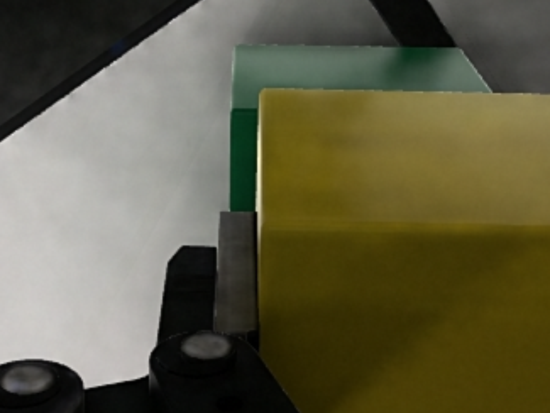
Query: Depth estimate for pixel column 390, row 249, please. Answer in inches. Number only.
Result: 5.1
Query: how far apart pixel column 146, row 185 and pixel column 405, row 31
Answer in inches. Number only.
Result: 30.1
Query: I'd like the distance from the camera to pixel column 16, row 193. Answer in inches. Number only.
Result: 10.2
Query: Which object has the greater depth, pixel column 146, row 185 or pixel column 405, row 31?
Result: pixel column 405, row 31
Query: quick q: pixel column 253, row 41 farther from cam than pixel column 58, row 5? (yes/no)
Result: no
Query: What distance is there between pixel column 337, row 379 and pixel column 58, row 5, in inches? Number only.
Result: 34.9
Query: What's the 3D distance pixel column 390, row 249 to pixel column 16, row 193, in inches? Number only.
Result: 5.8
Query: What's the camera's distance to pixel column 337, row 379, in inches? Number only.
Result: 5.4
